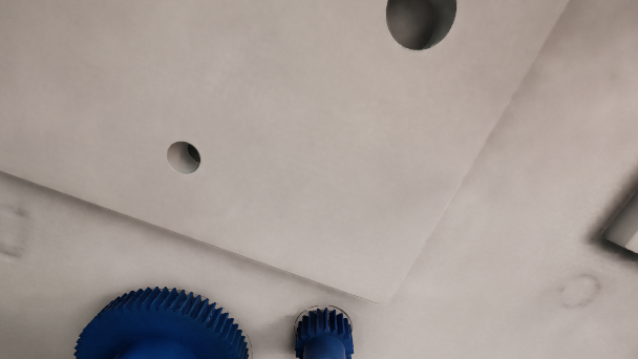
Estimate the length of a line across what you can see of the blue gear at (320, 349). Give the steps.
Actual size: about 2.2 cm
Endpoints: (294, 349), (353, 349)
Size in pixels = 353 - 294 = 59 px
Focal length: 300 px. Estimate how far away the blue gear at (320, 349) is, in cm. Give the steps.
Depth = focal length * actual size / size in pixels = 300 * 2.2 / 59 = 11.2 cm
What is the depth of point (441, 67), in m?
0.076
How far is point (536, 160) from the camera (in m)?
0.099
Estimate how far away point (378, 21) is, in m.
0.073
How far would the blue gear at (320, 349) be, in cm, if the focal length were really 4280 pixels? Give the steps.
Depth = focal length * actual size / size in pixels = 4280 * 2.2 / 59 = 159.6 cm
